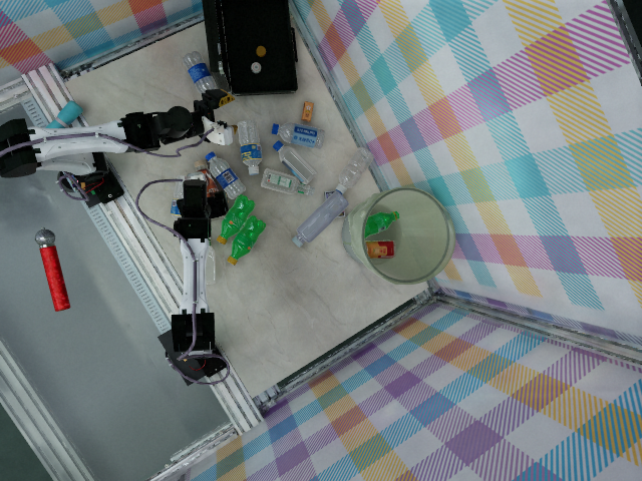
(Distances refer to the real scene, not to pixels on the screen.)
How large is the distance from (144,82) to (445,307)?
1.21 metres

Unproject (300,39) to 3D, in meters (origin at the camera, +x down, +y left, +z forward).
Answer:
(-0.648, 0.066, 1.424)

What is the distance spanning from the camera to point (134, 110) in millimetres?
1319

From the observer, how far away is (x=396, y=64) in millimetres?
1094

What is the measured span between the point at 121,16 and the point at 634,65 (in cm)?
122.4

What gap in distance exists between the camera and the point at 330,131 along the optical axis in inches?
57.18

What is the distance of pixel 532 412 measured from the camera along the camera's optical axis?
0.86m

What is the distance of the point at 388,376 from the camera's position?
50.87 inches

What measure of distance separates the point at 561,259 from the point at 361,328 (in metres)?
0.73

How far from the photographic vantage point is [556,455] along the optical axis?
0.74 m

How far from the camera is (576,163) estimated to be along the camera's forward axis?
29.52 inches

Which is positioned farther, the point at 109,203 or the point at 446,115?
the point at 109,203

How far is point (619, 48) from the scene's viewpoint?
0.59m

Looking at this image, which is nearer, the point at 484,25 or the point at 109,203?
the point at 484,25

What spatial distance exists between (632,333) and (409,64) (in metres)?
0.73

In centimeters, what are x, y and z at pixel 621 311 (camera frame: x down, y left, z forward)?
(13.3, -56.7, 83.4)

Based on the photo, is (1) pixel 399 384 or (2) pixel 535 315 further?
(1) pixel 399 384
